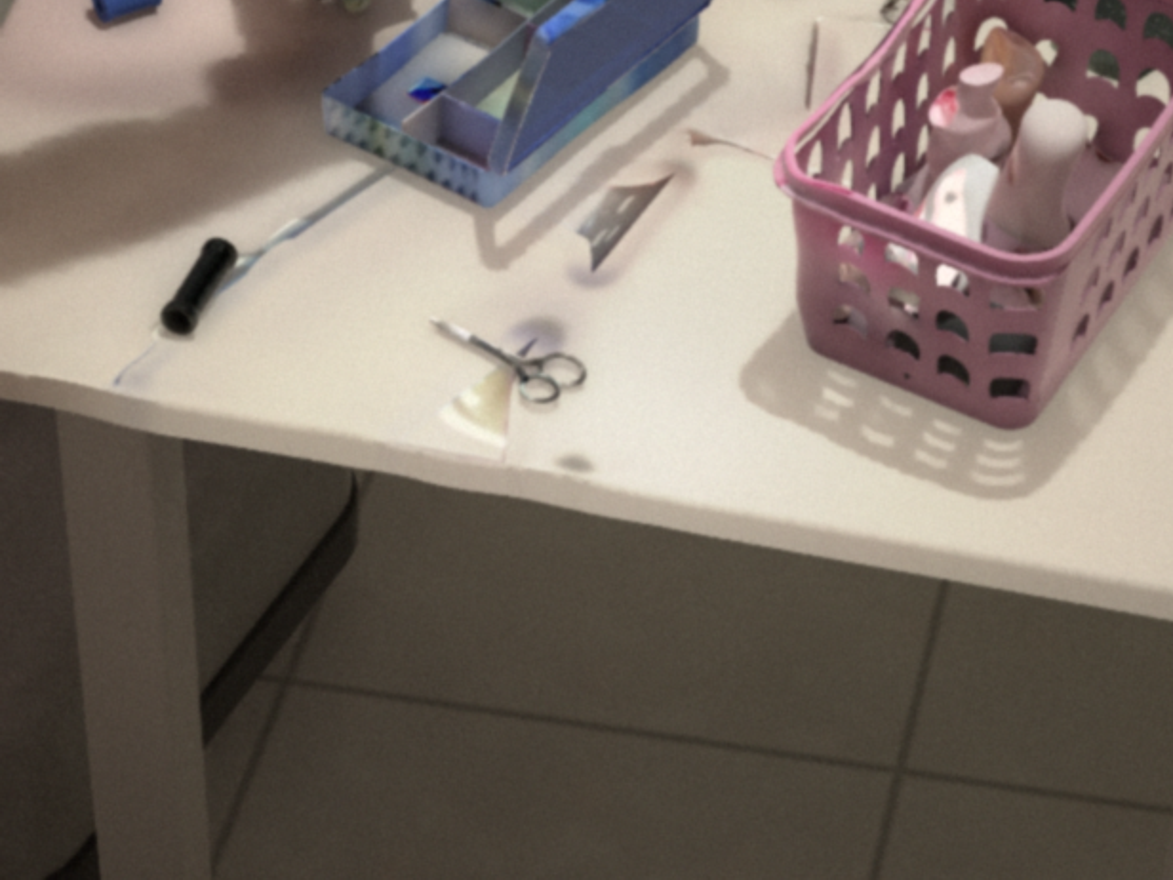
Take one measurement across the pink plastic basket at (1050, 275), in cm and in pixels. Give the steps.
Physical size: about 19.3 cm
Opposite edges: (860, 64), (1144, 271)
Apparent size = sqrt((1144 - 860)^2 + (271 - 64)^2) = 351 px
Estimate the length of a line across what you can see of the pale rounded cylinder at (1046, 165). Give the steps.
Physical size: about 8.0 cm
Opposite edges: (1022, 241), (1068, 102)
Apparent size = sqrt((1068 - 1022)^2 + (241 - 102)^2) = 146 px
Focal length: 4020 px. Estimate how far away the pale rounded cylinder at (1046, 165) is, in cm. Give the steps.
Depth = focal length * physical size / apparent size = 4020 * 8.0 / 146 = 220.3 cm
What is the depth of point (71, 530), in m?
2.29
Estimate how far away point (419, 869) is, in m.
2.83
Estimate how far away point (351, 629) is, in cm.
300.1
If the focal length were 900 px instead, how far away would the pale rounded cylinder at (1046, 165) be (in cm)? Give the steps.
Depth = focal length * physical size / apparent size = 900 * 8.0 / 146 = 49.3 cm
